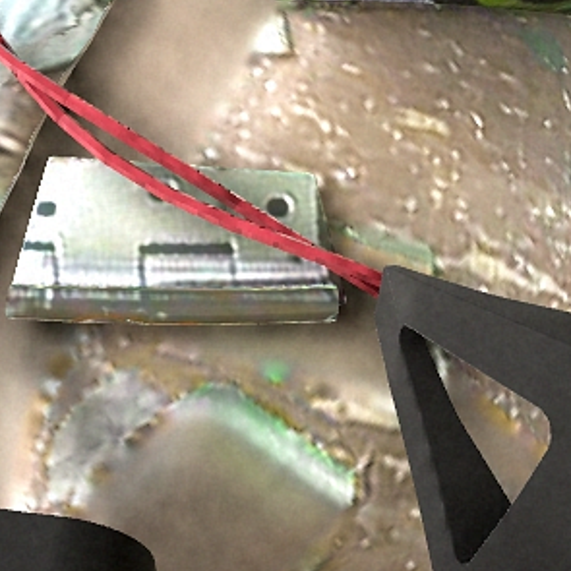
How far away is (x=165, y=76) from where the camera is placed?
128mm

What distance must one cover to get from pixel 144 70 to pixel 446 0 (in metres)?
0.10

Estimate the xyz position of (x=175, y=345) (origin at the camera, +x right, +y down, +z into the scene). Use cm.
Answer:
(-2.5, 1.4, 12.0)

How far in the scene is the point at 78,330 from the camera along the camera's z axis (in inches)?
4.57

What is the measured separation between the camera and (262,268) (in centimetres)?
12.1

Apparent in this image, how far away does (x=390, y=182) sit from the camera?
0.14 metres

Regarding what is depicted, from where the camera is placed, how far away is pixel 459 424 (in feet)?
0.32

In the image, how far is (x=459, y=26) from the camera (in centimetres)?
14.7

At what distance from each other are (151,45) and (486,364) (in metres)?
0.12

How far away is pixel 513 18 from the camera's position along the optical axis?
152mm

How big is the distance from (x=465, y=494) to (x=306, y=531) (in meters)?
0.04

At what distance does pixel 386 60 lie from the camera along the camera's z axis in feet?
0.46

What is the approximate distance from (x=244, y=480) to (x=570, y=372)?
0.267ft

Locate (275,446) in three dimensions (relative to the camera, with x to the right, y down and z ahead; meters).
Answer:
(-0.001, 0.038, 0.120)

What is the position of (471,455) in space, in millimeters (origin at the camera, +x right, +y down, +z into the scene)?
(35, 33, 93)

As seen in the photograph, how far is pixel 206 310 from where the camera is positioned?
0.12 m
